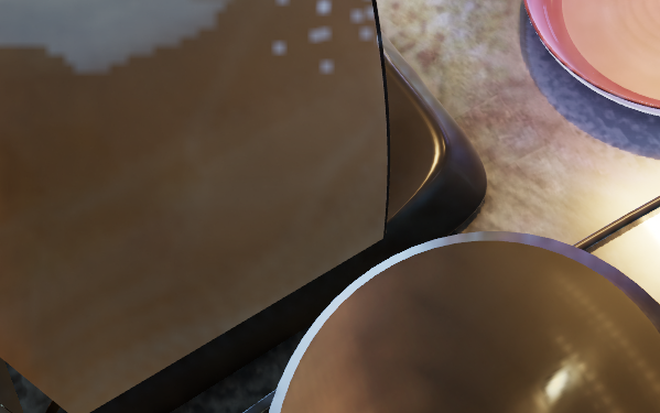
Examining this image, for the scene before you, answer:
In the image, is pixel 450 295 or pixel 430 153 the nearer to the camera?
pixel 450 295

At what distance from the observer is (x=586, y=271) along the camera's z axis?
28.5 centimetres

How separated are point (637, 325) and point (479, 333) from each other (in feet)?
0.138

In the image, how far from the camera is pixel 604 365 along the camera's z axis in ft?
0.882

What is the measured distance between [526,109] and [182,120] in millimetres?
240

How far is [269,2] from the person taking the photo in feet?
1.082

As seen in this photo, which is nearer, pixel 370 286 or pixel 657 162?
pixel 370 286

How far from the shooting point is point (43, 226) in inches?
14.08

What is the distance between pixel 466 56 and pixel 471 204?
10.0 cm

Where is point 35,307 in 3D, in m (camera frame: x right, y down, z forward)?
(-0.106, 0.037, 0.387)

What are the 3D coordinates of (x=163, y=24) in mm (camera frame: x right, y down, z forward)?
(-50, -55, 317)

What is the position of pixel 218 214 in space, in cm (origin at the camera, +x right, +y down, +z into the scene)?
(-4.2, 0.3, 39.7)

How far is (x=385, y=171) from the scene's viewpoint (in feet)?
1.402

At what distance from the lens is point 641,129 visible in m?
0.514

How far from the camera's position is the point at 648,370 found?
0.872ft

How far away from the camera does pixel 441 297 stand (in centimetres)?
29.0

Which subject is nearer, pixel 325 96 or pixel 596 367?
pixel 596 367

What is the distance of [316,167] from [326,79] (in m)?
0.046

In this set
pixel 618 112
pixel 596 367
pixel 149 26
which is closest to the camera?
pixel 596 367

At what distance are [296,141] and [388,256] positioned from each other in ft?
0.399

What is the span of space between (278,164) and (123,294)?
7.8cm

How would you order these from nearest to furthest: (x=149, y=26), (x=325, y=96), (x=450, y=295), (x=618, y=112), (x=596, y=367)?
(x=596, y=367) → (x=450, y=295) → (x=149, y=26) → (x=325, y=96) → (x=618, y=112)

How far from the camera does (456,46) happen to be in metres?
0.568
